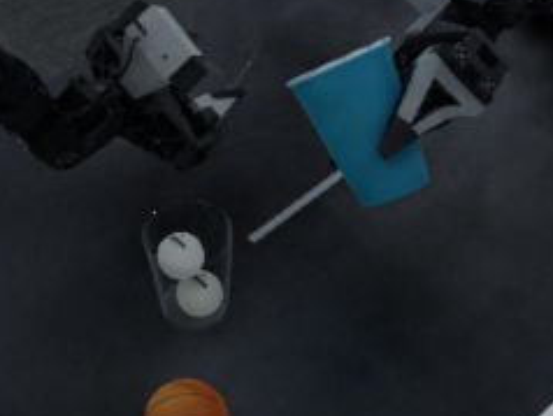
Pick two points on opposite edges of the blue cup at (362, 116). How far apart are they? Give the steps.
Actual size ≈ 11.9 cm
Endpoints: (337, 59), (398, 197)
Size in pixels = √((398 - 337)² + (197 - 59)²) = 151 px
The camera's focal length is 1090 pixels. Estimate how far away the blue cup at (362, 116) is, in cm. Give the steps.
Distance from the camera = focal length · actual size / size in pixels = 1090 · 11.9 / 151 = 85.9 cm
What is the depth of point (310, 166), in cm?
106.3
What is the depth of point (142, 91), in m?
0.928
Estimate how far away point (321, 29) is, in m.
1.222
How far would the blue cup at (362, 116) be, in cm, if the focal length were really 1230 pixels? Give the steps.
Distance from the camera = focal length · actual size / size in pixels = 1230 · 11.9 / 151 = 96.9 cm
